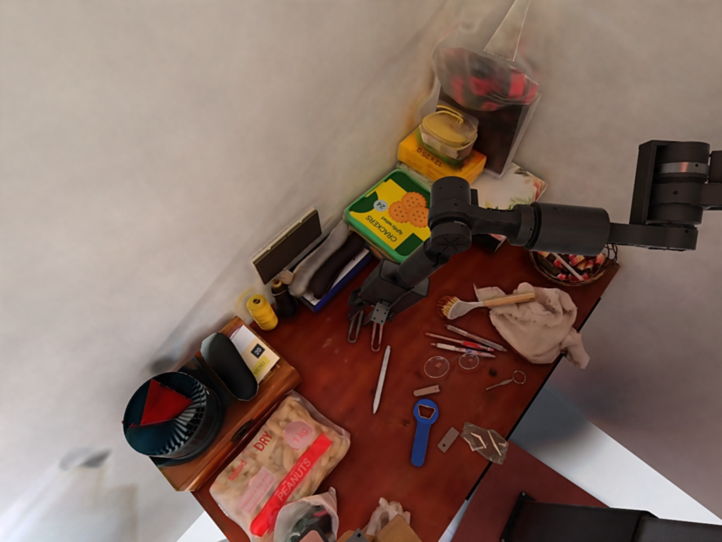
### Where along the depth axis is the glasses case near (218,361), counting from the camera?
Approx. 0.71 m.

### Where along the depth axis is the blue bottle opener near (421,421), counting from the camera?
Approx. 0.77 m.

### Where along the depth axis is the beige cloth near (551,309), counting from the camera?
Approx. 0.81 m.

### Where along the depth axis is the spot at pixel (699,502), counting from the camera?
Approx. 1.47 m.

